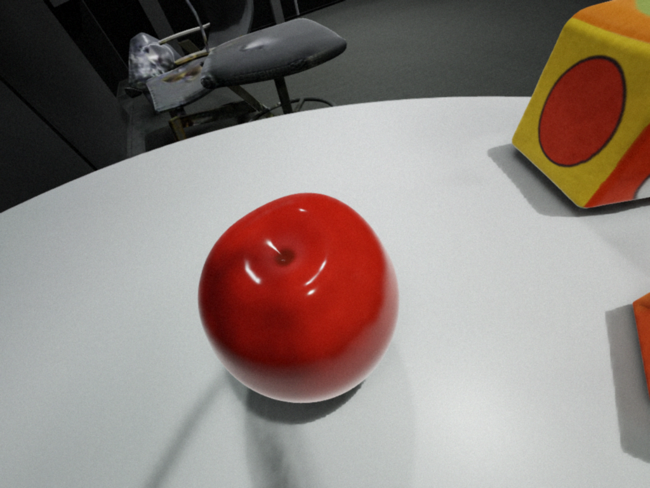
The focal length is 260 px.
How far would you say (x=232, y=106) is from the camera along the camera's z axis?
1.534m

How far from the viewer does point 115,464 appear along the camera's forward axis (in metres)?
0.115

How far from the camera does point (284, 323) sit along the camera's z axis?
68 millimetres

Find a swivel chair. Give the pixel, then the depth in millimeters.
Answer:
(257, 58), 951 millimeters

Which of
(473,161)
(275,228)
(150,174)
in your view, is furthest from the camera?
(150,174)

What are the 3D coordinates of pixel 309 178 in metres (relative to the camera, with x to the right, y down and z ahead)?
(-0.013, -0.054, 0.219)

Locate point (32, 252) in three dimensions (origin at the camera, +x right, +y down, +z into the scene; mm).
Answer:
(-249, 7, 222)

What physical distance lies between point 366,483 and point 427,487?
0.022 meters

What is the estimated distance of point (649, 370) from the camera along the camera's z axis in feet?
0.332

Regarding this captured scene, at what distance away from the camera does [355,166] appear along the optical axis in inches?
8.61

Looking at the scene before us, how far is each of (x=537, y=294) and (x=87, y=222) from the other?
1.112 ft

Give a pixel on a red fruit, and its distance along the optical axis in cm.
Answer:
(325, 272), 7.3 cm

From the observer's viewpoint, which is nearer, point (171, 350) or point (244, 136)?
point (171, 350)

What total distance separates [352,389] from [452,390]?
42mm

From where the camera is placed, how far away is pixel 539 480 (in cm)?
9.1

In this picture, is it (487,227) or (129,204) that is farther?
(129,204)

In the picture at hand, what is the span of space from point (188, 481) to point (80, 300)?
0.145 m

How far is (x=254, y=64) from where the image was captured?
92.8cm

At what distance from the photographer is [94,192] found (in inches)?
10.48
